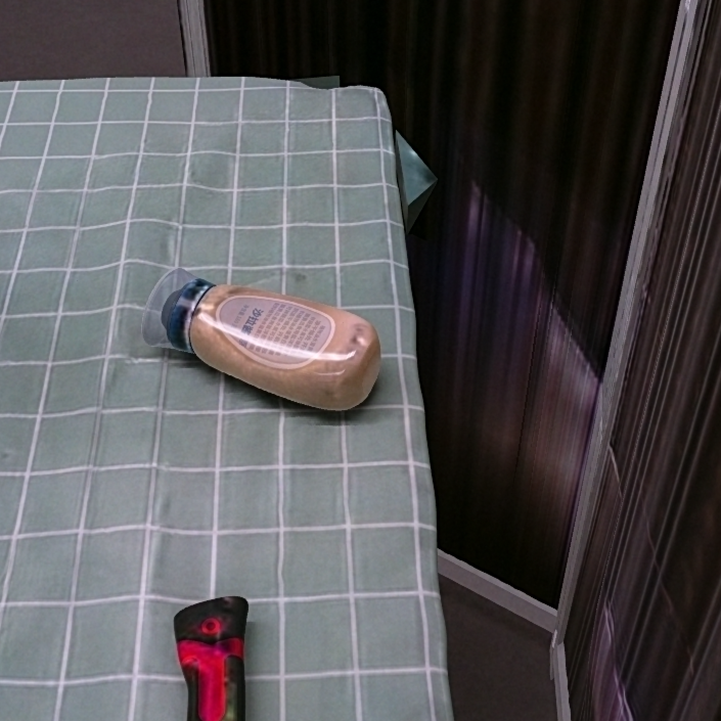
Input: Given 2000 mm, is point column 14, row 134 nearer the camera than that?
A) Yes
B) No
Output: A
Input: 2000 mm: is the beige sauce bottle near column 236, row 340 farther than that from the camera?
A) No
B) Yes
Output: A
Input: For the log: distance between the beige sauce bottle near column 236, row 340 and point column 190, row 665?
A) 487 mm
B) 222 mm
C) 150 mm
D) 329 mm
Output: B
Input: Work out how far point column 132, row 106 is from the camera's viewpoint.
A) 2092 mm
B) 1466 mm
C) 720 mm
D) 1027 mm
Output: D
Input: Which has the lower depth value, point column 190, row 665 or point column 390, row 449?
A) point column 390, row 449
B) point column 190, row 665
Output: B
Input: i need the depth for point column 165, row 116
A) 1019 mm
B) 1985 mm
C) 3870 mm
D) 523 mm
Output: A
Input: What's the range from the camera to point column 159, row 659?
A) 366 mm
B) 648 mm
C) 1147 mm
D) 207 mm
Output: B
Input: Tell me the distance from the camera to point column 335, row 351.
A) 3121 mm
B) 752 mm
C) 1532 mm
D) 6359 mm
Output: B
